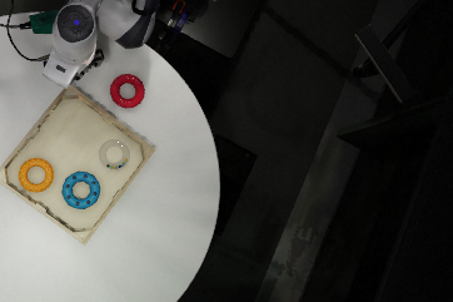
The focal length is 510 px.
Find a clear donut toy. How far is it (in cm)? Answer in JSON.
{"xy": [105, 163], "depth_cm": 133.0}
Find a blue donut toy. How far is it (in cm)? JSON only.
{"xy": [91, 196], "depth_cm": 130.9}
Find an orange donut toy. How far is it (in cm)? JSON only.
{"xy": [49, 176], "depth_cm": 129.8}
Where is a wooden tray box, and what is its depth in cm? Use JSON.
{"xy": [74, 149], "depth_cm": 134.0}
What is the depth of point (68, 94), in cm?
130.3
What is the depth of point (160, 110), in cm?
140.1
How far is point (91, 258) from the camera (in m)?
1.320
